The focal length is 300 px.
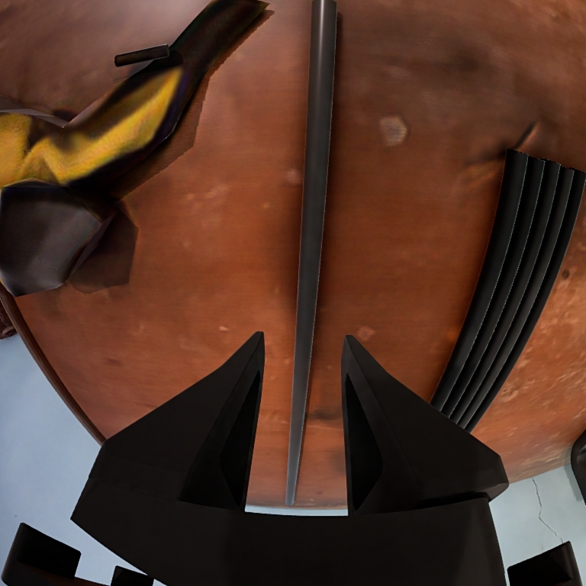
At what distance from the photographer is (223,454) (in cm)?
8.9

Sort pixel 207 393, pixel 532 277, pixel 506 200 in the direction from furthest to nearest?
pixel 532 277
pixel 506 200
pixel 207 393

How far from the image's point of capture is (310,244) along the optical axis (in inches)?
5.22

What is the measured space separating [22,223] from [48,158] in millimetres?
33

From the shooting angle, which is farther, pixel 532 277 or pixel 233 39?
pixel 532 277

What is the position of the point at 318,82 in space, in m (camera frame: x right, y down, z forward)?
(0.010, -0.079, 0.095)

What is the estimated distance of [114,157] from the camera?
0.109m

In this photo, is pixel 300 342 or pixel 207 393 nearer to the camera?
pixel 207 393

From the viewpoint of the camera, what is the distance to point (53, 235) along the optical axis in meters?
0.105

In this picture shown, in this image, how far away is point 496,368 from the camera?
0.559 ft

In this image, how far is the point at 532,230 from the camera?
11.9cm

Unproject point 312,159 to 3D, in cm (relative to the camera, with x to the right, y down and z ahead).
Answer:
(0.8, -5.3, 11.2)

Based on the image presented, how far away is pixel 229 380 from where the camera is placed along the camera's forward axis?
0.073m

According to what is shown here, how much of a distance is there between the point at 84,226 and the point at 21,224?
31mm

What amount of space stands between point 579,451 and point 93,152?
0.610 metres

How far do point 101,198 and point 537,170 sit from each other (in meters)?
0.215

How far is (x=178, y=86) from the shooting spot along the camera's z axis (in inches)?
3.91
